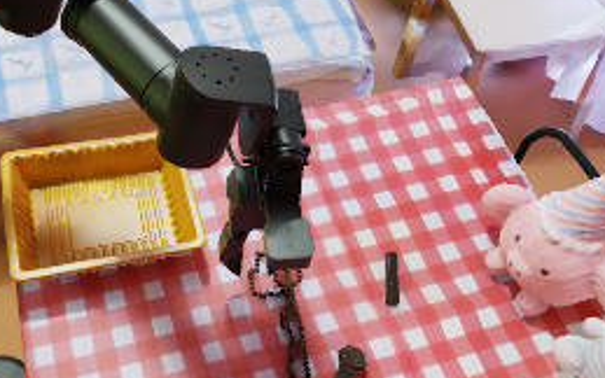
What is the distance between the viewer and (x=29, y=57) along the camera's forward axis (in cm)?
156.0

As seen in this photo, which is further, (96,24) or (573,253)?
(573,253)

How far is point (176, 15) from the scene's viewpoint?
1.692 m

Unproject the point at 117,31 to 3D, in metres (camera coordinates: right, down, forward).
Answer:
(-0.196, -0.168, 0.787)

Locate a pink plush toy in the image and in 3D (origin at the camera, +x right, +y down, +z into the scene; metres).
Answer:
(575, 248), at (0.326, 0.069, 1.003)

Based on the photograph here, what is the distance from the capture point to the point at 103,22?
2.599ft

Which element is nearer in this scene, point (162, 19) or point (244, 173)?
point (244, 173)

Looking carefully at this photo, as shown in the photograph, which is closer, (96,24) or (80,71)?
(96,24)

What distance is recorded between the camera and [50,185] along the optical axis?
1090mm

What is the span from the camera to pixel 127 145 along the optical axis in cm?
108.7

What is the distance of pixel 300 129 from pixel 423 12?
1.459 meters

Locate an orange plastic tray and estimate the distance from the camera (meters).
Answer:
(101, 211), 1.080 meters

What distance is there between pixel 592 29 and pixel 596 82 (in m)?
0.213

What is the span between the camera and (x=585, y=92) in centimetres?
210.6

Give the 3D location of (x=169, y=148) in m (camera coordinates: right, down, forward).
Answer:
(-0.139, -0.043, 0.783)

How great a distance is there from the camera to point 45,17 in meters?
0.826

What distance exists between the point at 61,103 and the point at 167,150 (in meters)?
0.799

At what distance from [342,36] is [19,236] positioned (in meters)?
0.952

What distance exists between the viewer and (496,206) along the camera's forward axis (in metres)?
1.089
